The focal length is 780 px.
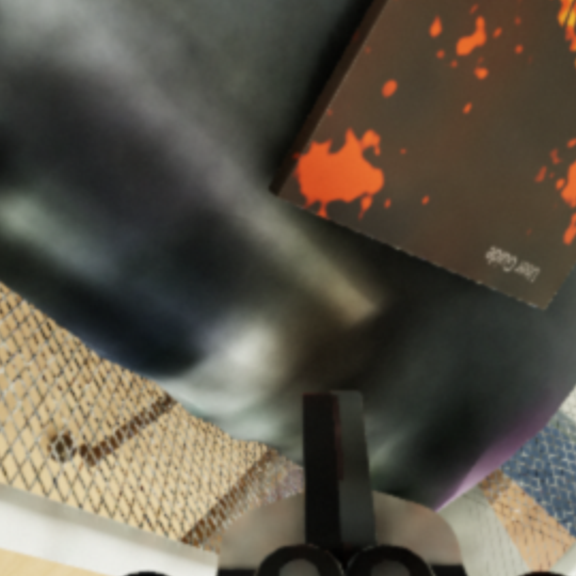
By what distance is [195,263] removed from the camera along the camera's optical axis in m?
0.210

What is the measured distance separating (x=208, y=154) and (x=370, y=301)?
0.087 metres

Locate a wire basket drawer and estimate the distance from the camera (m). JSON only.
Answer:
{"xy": [48, 532], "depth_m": 0.165}

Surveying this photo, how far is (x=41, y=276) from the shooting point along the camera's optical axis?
0.194 m

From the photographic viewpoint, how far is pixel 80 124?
0.172 metres

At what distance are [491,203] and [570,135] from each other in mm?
37

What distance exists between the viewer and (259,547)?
0.378 feet

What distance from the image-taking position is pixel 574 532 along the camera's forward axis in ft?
1.458

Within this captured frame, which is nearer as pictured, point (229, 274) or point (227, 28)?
point (227, 28)

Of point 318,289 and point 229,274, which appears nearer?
point 229,274

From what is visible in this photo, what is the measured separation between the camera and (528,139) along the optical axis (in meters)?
0.244

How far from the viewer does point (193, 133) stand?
7.25 inches

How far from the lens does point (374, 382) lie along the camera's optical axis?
0.282m

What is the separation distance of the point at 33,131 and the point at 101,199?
0.081ft

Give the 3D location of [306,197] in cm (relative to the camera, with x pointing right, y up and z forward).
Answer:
(0.5, 2.4, 20.5)

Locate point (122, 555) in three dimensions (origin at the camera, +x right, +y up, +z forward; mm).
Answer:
(-38, -62, 183)

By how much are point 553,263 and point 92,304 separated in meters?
0.172
